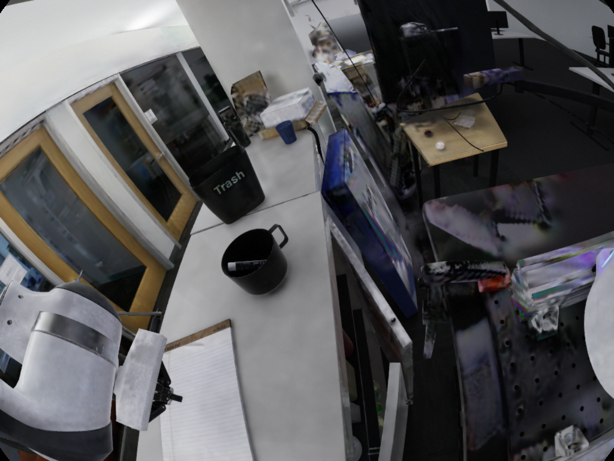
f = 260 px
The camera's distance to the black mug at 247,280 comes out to 47.4 cm.
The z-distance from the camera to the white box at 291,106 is 102.0 cm.
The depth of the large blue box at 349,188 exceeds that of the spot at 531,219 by 50.8 cm.
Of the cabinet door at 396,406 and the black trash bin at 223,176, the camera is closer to the cabinet door.
